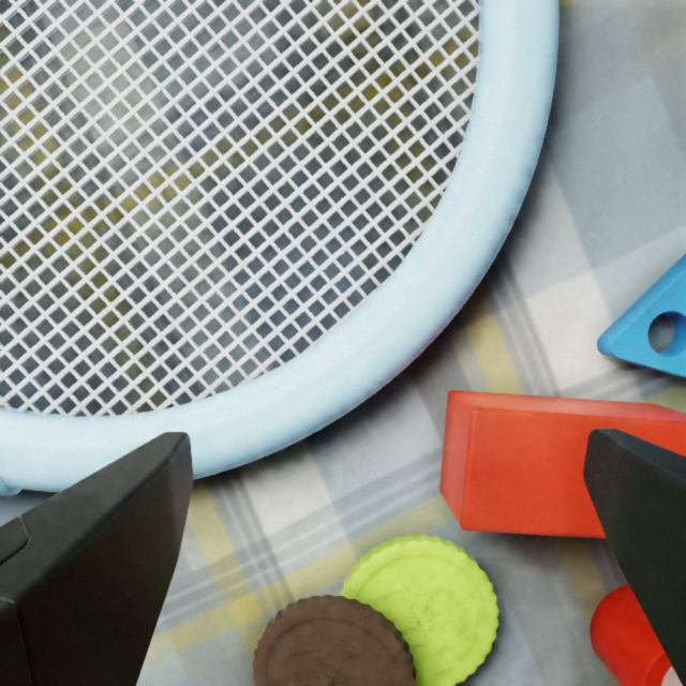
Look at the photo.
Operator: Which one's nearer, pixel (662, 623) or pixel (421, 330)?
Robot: pixel (662, 623)
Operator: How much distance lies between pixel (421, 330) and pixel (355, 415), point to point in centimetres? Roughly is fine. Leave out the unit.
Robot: 3
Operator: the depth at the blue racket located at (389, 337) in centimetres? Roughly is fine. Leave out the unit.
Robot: 15
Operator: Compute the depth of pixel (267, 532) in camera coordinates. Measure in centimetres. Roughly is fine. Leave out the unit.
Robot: 17
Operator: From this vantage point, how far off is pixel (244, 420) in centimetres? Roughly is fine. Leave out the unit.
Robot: 15
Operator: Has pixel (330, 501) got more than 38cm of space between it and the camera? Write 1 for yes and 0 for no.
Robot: 0
